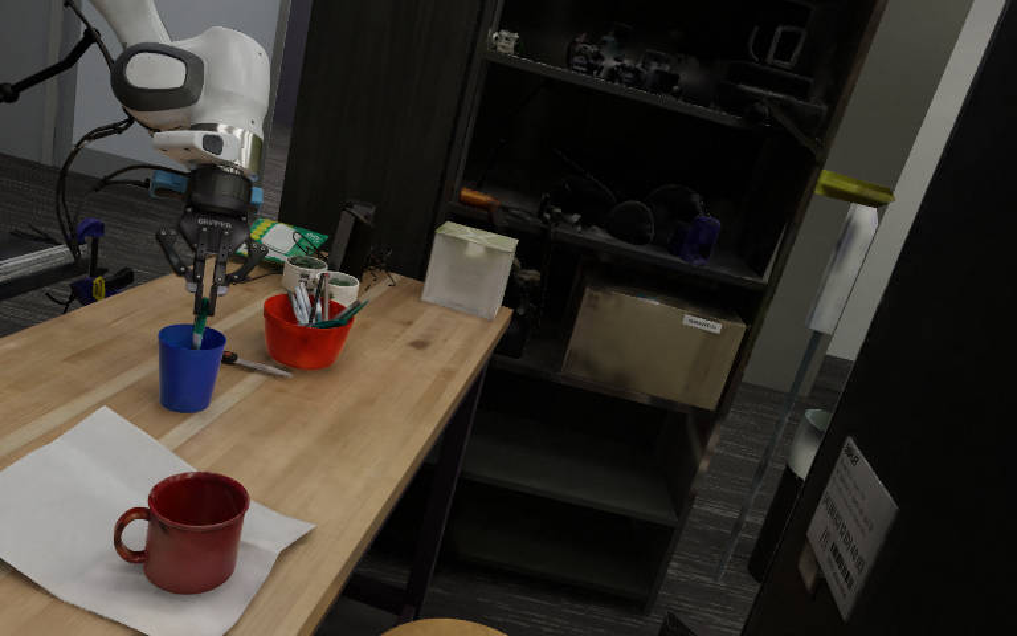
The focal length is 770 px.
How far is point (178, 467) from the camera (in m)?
0.849
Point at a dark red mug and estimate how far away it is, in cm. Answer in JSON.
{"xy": [213, 509], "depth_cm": 76.0}
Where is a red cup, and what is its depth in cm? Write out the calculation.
Location: (317, 347)
Edges: (263, 322), (342, 349)
Size in pixels = √((342 − 263)² + (349 − 322)²) = 83 px
Real size ≈ 12.5 cm
Distance from the camera = focal length × real size ÷ size in pixels = 770 × 12.5 ÷ 83 = 116.0 cm
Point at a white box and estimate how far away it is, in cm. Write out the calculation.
Location: (470, 274)
Edges: (457, 309), (478, 229)
Size in pixels = √((478 − 457)² + (309 − 229)²) = 83 px
Real size ≈ 18.0 cm
Distance from the camera = focal length × real size ÷ size in pixels = 770 × 18.0 ÷ 83 = 167.0 cm
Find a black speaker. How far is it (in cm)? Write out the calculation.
Location: (347, 263)
Edges: (342, 272), (360, 215)
Size in pixels = √((360 − 342)² + (272 − 215)²) = 60 px
Real size ≈ 11.7 cm
Distance from the camera = focal length × real size ÷ size in pixels = 770 × 11.7 ÷ 60 = 150.2 cm
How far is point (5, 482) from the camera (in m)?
0.748
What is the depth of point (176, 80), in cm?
90.9
